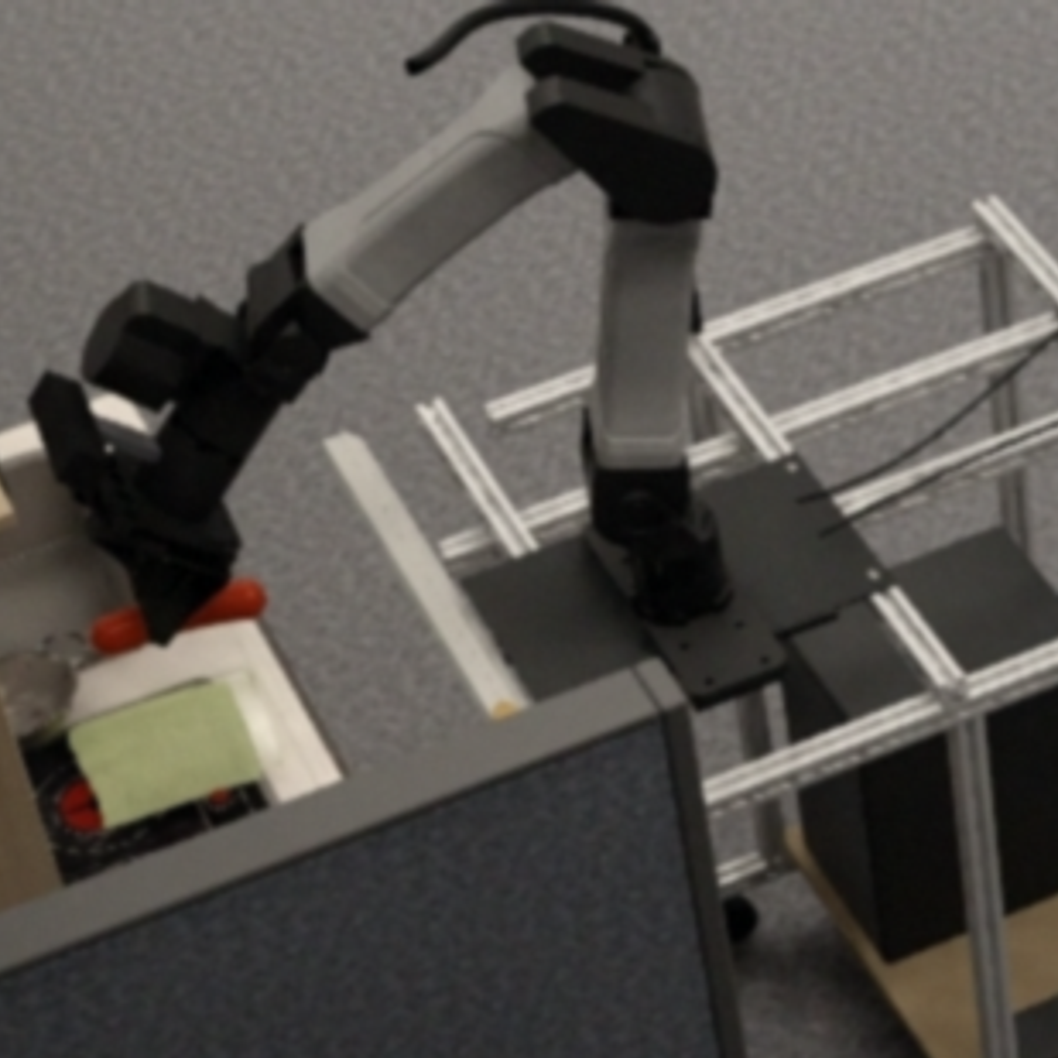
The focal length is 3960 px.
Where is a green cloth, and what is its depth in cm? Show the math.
Position in the image: (124, 775)
Edge pixels: (86, 778), (246, 725)
Span in pixels = √((246 - 86)² + (778 - 725)²) = 169 px
Actual span ≈ 10.9 cm
Distance from the camera = focal length · actual span / span in pixels = 3960 · 10.9 / 169 = 255.4 cm
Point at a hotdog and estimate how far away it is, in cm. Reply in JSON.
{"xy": [224, 607], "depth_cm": 257.0}
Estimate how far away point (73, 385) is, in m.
2.486
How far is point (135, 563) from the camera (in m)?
2.504
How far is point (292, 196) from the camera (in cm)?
417.1
